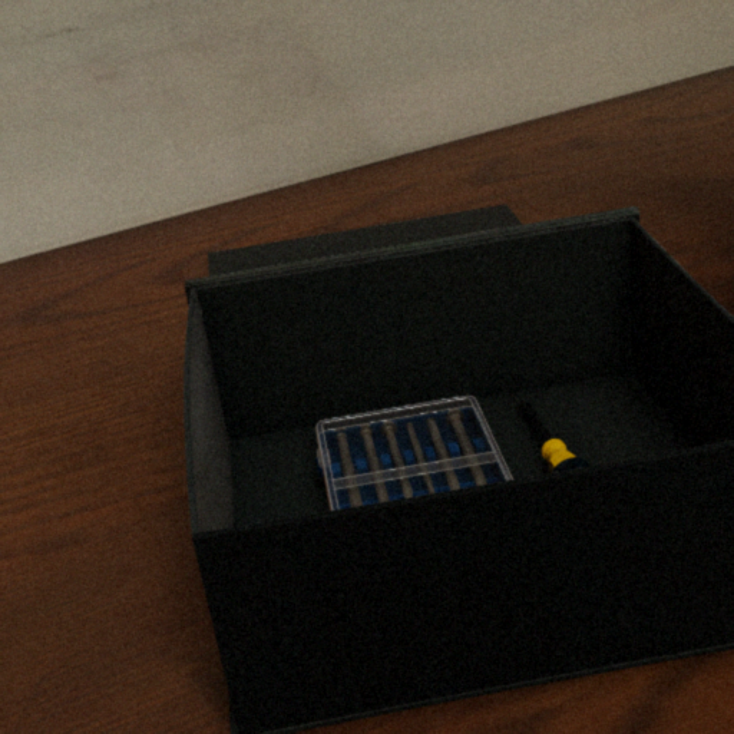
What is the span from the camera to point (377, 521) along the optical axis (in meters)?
0.31

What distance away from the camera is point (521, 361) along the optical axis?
50.2cm

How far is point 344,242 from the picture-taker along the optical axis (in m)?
0.70

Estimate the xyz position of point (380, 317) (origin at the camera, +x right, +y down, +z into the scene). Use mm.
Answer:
(6, -22, 483)

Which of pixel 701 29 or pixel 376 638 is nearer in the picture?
pixel 376 638

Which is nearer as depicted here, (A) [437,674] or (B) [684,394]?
(A) [437,674]

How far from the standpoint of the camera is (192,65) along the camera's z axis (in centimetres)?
75.6

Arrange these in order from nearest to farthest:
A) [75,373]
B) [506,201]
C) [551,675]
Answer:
[551,675] → [75,373] → [506,201]

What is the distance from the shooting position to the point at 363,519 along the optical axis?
0.31 m

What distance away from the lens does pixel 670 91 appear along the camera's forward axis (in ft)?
3.04

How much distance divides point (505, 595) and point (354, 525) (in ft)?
0.18

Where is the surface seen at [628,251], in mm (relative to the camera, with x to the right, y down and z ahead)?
(116, -51, 485)

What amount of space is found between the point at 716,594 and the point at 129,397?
1.047 ft

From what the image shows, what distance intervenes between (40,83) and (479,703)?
0.53m

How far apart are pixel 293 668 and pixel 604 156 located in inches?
22.02

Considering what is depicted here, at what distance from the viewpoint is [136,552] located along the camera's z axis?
441mm

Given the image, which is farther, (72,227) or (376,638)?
(72,227)

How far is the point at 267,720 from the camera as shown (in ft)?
1.13

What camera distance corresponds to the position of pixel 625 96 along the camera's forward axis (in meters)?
0.93

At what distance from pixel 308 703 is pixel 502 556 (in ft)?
0.26

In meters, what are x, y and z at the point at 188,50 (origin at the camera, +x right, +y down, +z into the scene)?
(-0.123, -0.217, 0.751)

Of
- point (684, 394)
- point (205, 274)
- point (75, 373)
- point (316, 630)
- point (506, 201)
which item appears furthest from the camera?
point (506, 201)

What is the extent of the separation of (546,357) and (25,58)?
0.41 meters
